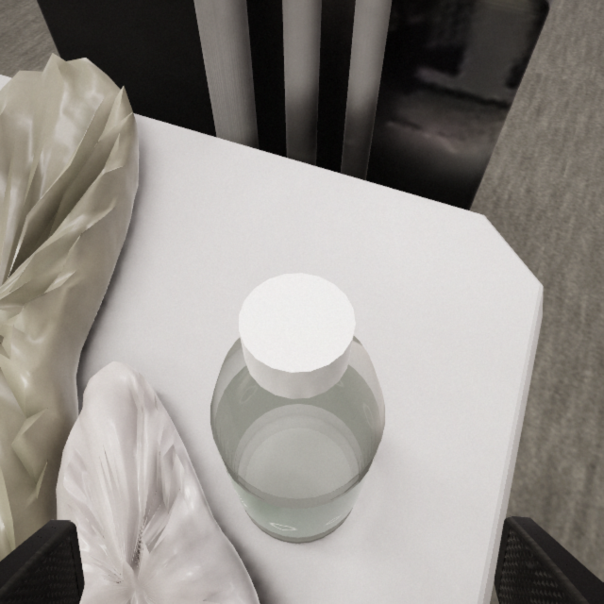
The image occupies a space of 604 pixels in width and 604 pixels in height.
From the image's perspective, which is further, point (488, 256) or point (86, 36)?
point (86, 36)

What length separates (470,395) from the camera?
0.926 ft

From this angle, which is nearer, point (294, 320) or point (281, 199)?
point (294, 320)

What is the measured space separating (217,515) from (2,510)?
95 mm

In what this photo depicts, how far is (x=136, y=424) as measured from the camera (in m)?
0.234

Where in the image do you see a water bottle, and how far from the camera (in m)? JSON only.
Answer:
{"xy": [315, 372], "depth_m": 0.118}

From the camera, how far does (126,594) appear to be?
19.2 cm

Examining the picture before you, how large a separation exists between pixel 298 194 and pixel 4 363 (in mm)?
228

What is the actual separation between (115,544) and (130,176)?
9.60 inches

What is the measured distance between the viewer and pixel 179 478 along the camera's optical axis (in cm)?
21.9

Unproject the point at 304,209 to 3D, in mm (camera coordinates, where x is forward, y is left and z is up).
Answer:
(366, -2, 69)

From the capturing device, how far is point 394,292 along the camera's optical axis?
1.062 feet

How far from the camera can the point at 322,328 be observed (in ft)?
0.404

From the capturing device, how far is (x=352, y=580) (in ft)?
0.754

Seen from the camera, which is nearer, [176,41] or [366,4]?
[366,4]

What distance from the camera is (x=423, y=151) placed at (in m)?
0.457

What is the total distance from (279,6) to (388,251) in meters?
0.238

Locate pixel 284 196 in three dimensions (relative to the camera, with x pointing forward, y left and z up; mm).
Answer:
(374, 13, 81)
